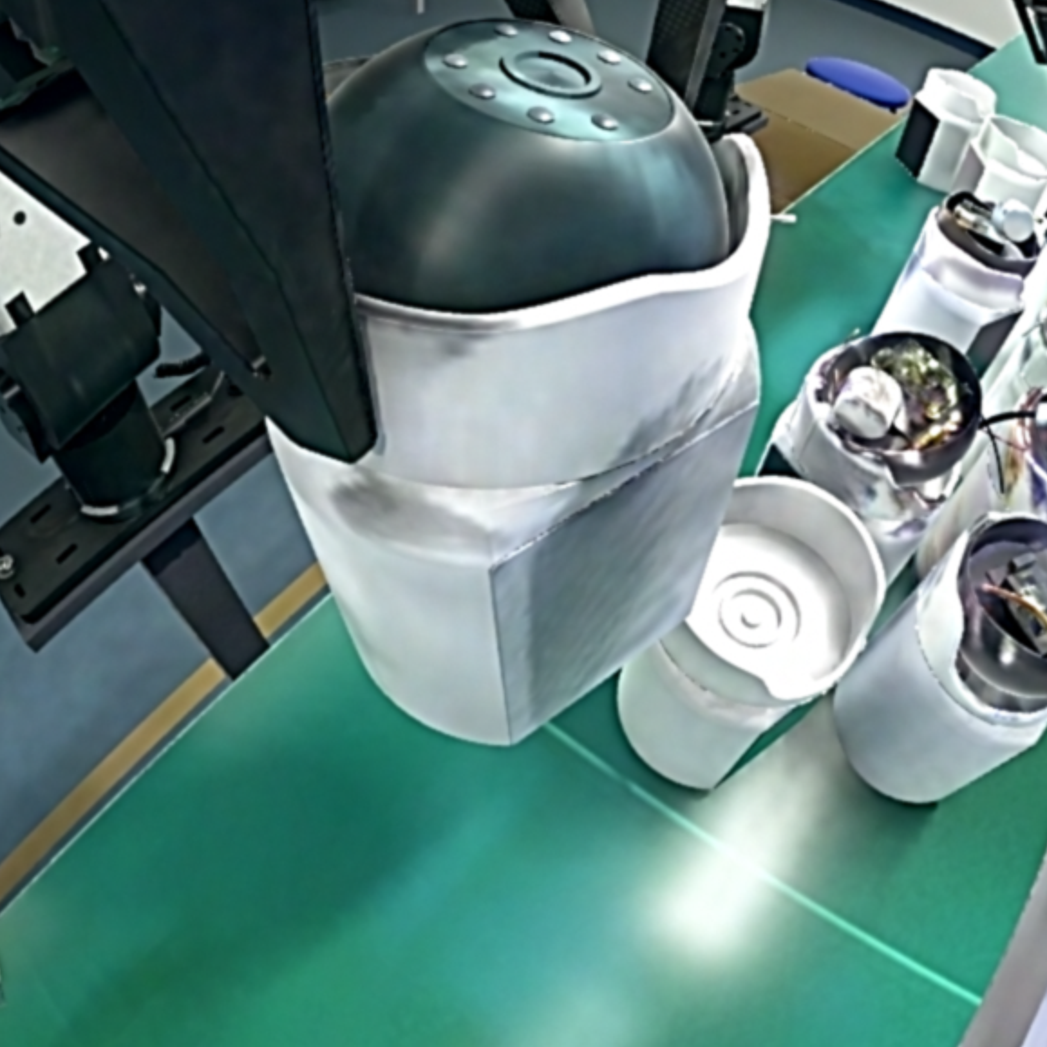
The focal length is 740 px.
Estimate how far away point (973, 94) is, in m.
0.691
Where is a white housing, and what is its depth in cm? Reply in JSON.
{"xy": [590, 499], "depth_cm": 11.2}
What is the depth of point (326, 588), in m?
1.180
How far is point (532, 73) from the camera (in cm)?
9.0
